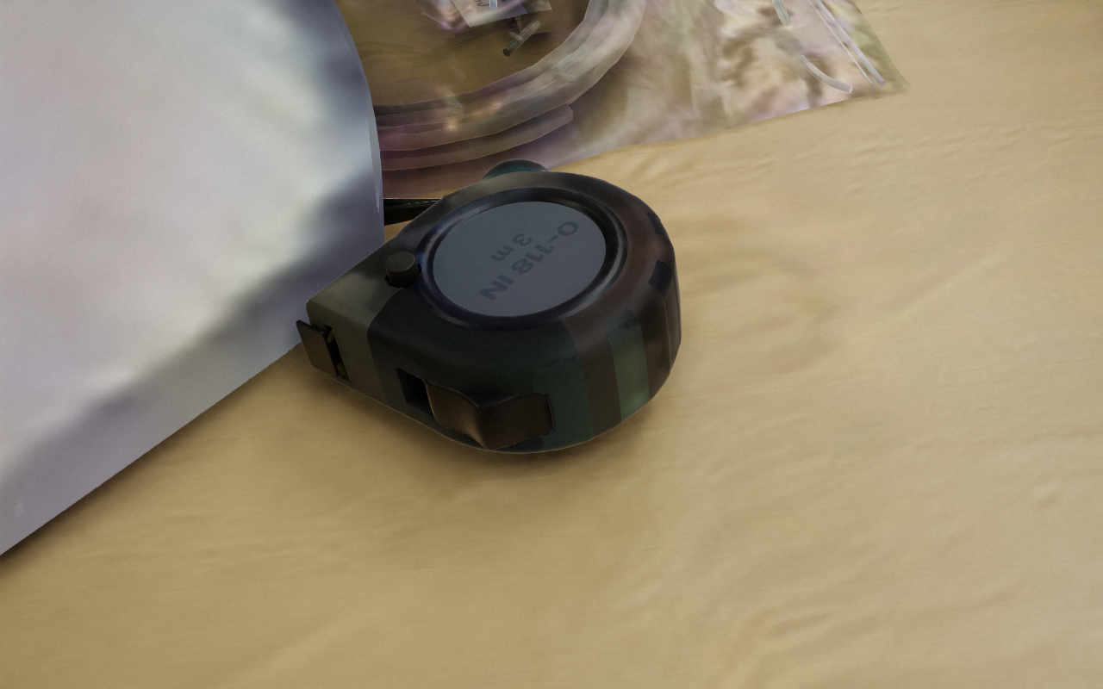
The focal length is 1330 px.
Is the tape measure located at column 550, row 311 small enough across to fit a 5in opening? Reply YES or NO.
YES
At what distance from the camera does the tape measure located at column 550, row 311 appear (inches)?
9.6
